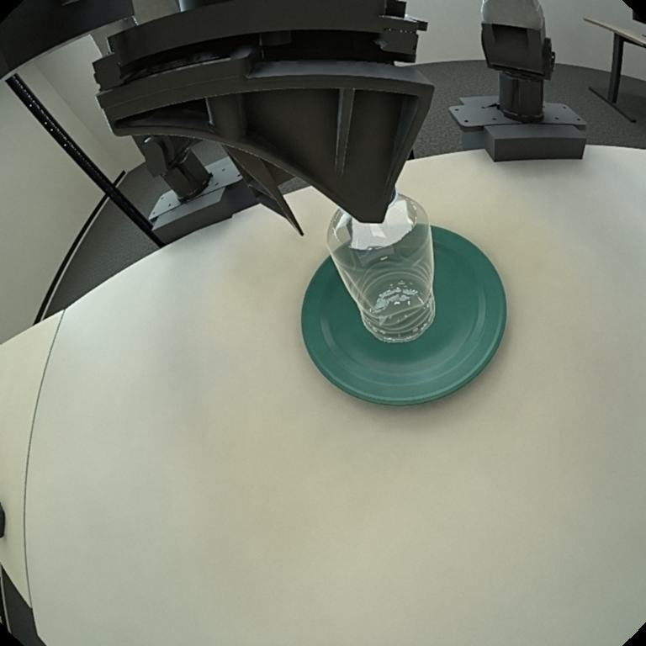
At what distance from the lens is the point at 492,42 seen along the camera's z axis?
0.625 ft

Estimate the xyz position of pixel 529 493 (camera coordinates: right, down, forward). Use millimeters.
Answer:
(140, 116, 150)

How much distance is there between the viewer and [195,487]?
231 millimetres

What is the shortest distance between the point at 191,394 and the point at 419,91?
0.30m

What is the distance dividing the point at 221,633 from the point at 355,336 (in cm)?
29.8

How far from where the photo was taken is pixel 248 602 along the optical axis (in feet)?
0.55

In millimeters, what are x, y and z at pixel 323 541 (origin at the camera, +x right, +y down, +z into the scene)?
(0, 158, 181)

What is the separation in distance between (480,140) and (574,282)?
237 mm

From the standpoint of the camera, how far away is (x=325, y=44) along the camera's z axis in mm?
66

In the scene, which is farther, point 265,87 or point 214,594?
point 214,594

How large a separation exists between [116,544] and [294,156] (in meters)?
0.40

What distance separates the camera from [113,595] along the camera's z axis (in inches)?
7.41

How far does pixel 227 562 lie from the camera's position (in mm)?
189

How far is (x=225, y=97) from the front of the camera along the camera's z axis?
0.07 m

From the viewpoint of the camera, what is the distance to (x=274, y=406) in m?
0.25

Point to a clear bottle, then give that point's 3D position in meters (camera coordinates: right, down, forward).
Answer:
(390,303), at (0.040, -0.012, 0.178)

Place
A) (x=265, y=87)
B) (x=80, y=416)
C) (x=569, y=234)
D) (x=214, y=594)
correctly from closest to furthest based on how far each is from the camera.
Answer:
(x=265, y=87) < (x=214, y=594) < (x=569, y=234) < (x=80, y=416)

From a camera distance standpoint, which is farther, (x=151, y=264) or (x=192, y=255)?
(x=151, y=264)
